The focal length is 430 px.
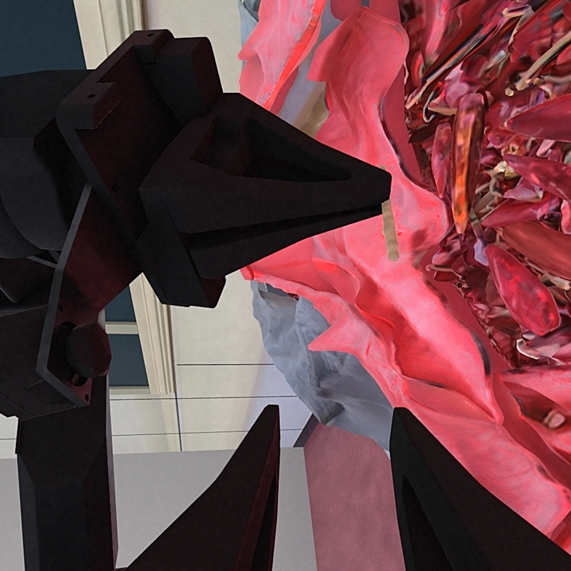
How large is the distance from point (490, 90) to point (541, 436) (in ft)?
0.76

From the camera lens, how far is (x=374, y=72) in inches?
13.39

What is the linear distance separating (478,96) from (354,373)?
30.4cm

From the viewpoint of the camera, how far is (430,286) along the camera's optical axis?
328mm

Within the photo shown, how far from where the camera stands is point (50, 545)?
1.403ft

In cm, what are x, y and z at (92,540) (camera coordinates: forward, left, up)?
(44.3, 19.8, -26.2)

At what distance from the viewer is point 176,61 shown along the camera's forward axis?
0.520 ft

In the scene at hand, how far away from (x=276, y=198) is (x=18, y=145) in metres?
0.09

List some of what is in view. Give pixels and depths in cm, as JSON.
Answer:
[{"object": "pinkish red chili", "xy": [442, 177], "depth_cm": 31.1}, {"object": "mottled orange chili", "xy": [470, 127], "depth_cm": 27.8}]

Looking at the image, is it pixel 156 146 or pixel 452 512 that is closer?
pixel 452 512

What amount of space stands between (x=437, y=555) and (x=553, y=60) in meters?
0.26

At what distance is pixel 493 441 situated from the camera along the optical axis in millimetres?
290

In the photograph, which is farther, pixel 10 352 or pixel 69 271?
pixel 69 271

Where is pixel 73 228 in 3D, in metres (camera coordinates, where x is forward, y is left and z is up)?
(0.148, 0.073, 0.019)

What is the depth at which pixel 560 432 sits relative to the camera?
27.5cm

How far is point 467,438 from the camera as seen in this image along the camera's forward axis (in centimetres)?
29.8

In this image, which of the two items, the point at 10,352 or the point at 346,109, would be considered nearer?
the point at 10,352

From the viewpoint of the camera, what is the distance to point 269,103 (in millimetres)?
267
